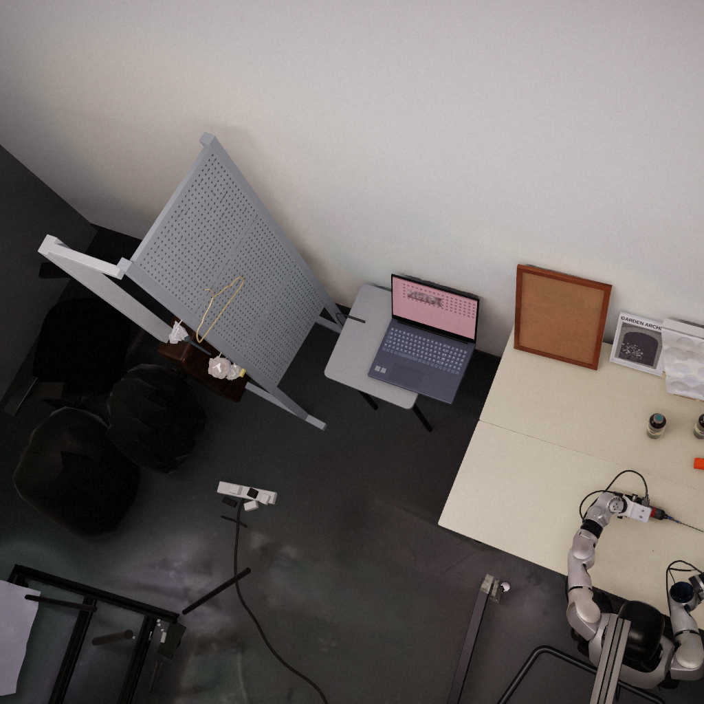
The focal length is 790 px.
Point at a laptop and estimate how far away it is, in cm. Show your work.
Pixel: (426, 364)
Endpoints: (410, 391), (440, 287)
Apparent span = sqrt((440 - 410)**2 + (391 - 287)**2) = 108 px
Physical span ~ 41.8 cm
Depth = focal length * physical span / apparent span = 790 * 41.8 / 108 = 305.8 cm
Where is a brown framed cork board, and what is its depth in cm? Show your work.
Pixel: (574, 328)
Endpoints: (514, 307), (604, 327)
Apparent span = sqrt((604 - 514)**2 + (327 - 307)**2) = 92 px
Physical span ~ 29.7 cm
Depth = focal length * physical span / apparent span = 790 * 29.7 / 92 = 255.0 cm
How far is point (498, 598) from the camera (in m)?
3.219
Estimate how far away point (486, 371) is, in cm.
365.3
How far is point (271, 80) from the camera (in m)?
2.141
